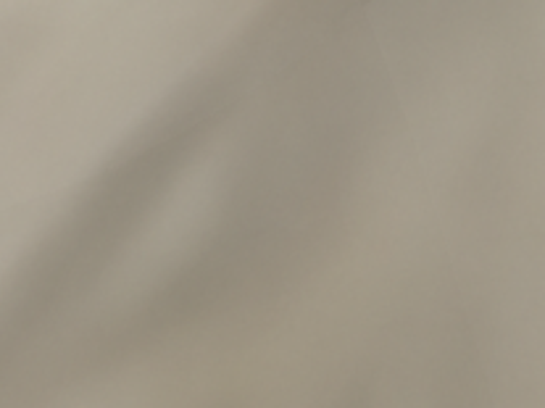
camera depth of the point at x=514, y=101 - 18.7 cm.
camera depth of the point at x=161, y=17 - 26.2 cm.
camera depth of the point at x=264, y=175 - 20.5 cm.
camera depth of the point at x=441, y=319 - 17.9 cm.
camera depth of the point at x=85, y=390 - 20.0 cm.
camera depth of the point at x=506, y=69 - 18.9 cm.
